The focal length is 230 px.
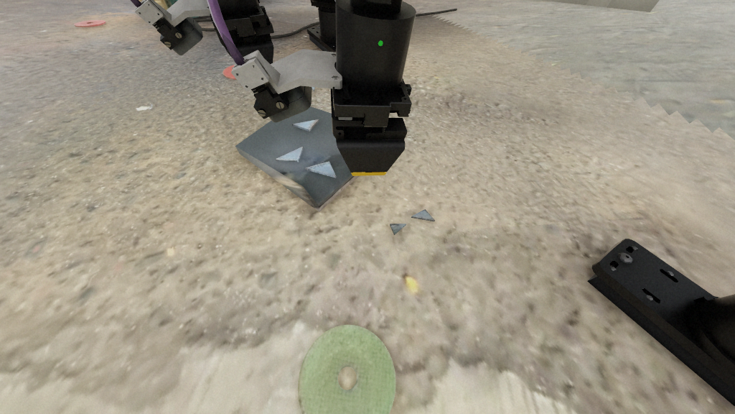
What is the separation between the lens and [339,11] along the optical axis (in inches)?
6.08

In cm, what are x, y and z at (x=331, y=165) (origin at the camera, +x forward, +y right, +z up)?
(32.4, -5.0, 5.8)

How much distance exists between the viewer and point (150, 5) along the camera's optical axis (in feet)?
0.81

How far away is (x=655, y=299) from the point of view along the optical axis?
0.727 feet

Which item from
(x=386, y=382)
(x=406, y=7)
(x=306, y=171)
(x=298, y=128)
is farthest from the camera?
(x=298, y=128)

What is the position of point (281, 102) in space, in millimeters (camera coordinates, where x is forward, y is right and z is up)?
(185, -69, 84)

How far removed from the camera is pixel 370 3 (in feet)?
0.48

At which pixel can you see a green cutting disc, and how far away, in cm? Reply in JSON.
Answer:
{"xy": [325, 362], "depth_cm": 19.7}

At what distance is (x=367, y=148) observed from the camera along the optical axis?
0.20m

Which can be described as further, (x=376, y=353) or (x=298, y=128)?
(x=298, y=128)

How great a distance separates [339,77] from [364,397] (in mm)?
253

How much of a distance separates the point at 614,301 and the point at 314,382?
307 mm

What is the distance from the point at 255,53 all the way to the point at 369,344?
0.815 feet

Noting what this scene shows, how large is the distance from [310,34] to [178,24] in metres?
0.44

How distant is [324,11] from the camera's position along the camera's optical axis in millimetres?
541

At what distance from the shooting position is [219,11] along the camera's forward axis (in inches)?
6.07

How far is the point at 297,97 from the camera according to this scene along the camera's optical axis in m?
0.20

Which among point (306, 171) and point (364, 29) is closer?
point (364, 29)
